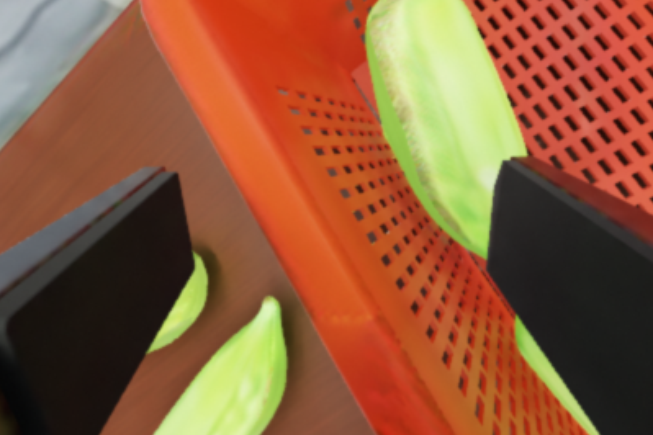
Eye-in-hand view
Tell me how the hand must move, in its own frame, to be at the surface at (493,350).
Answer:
The gripper should go 5.8 centimeters to the right, 6.8 centimeters down and 3.4 centimeters forward.
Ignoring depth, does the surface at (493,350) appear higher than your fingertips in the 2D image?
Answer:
No.
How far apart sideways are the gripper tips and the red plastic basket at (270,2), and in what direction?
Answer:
About 2.3 centimeters to the left, I think.
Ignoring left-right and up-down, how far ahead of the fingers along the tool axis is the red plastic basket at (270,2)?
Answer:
Looks like 8.1 centimeters.
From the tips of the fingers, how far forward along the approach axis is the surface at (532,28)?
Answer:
Something like 11.8 centimeters.
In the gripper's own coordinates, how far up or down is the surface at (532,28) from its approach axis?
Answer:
Shift 3.9 centimeters up to line up.
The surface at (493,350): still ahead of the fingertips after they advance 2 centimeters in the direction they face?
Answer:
Yes
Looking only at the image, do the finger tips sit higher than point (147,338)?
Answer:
Yes.
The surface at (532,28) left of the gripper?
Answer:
No
